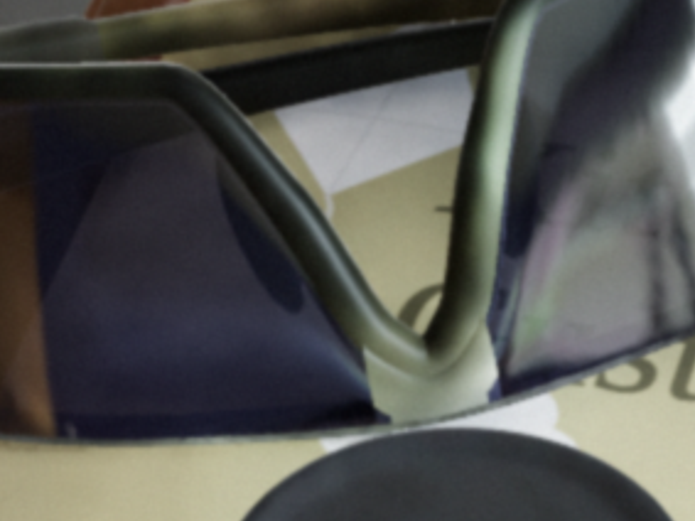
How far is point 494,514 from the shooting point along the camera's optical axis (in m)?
0.360

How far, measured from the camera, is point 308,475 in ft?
1.189

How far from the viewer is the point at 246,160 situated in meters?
0.482

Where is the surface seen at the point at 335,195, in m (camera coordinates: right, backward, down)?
(-0.001, -0.519, -0.006)

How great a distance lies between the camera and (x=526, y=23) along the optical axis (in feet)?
1.585

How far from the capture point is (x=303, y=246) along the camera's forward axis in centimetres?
48.4

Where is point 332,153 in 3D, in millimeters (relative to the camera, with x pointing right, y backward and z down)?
(-1, -524, -10)

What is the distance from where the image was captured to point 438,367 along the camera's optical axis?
1.603 feet

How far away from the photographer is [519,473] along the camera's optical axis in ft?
1.190

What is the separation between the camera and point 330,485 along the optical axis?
1.188 feet

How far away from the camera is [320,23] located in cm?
53.0
